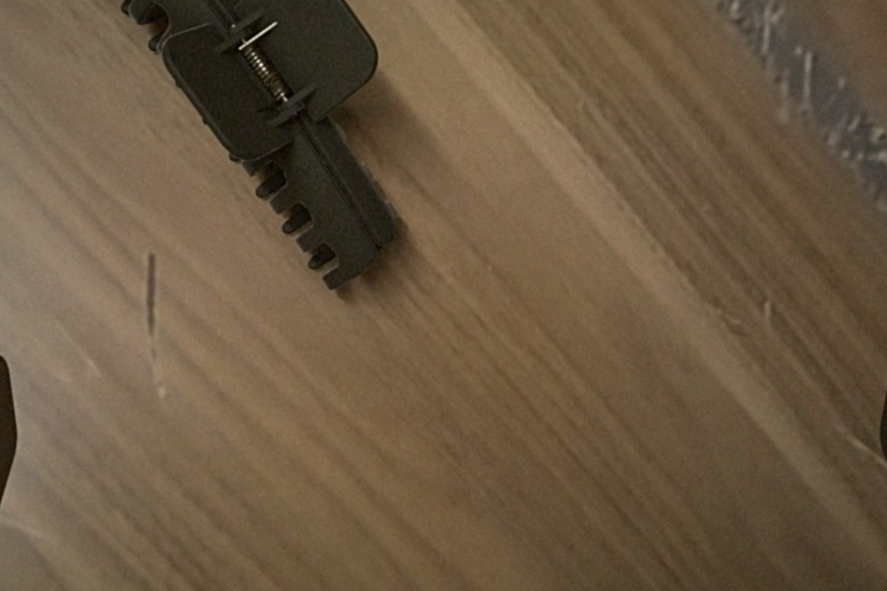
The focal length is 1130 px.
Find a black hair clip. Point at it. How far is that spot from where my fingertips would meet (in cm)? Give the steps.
Where the fingertips would meet: at (453, 405), depth ≈ 11.2 cm
Black hair clip: at (284, 72), depth ≈ 27.4 cm
Forward = object depth - fingertip depth = 27.4 - 11.2 = 16.2 cm
Right of the fingertips ≈ -3.3 cm
Down from the fingertips ≈ -6.1 cm
Distance = sqrt(forward^2 + right^2 + down^2) = sqrt(16.2^2 + (-3.3)^2 + (-6.1)^2) = 17.6 cm
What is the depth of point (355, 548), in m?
0.309
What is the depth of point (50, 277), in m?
0.295
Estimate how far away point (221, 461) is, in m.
0.302
